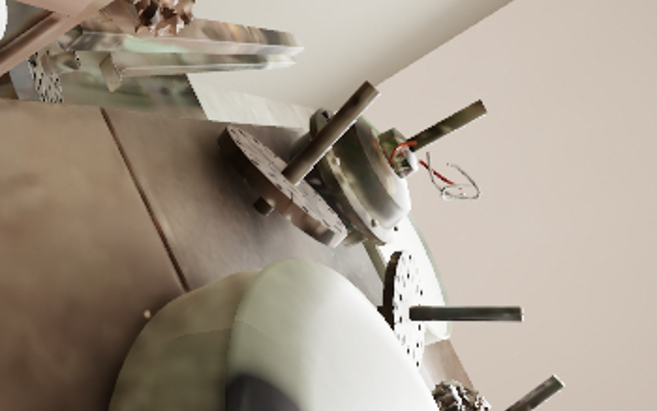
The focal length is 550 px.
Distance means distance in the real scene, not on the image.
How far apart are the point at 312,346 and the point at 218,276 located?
5.20 inches

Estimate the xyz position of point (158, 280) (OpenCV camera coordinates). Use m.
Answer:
(-0.102, 0.045, 0.313)

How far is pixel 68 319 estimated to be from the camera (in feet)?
0.784

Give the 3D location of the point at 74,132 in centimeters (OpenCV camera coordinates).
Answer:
(-15.1, -4.4, 30.7)

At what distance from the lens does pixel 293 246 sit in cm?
51.1

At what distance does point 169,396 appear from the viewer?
215 millimetres

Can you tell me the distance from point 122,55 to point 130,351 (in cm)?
34.2

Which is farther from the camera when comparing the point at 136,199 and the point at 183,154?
the point at 183,154

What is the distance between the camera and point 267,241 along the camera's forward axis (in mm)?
468

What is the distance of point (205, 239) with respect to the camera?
0.381 metres

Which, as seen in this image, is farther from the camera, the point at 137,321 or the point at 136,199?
the point at 136,199

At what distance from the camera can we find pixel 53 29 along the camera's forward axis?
0.954 ft

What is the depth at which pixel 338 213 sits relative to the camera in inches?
22.22

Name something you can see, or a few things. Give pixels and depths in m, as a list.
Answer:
- brown slotted disc [250, 158]: 0.416 m
- white slotted disc [402, 304]: 0.580 m

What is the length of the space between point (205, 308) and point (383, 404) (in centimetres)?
11.5

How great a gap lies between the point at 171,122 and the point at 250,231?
0.108 meters

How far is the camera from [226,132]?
0.439m
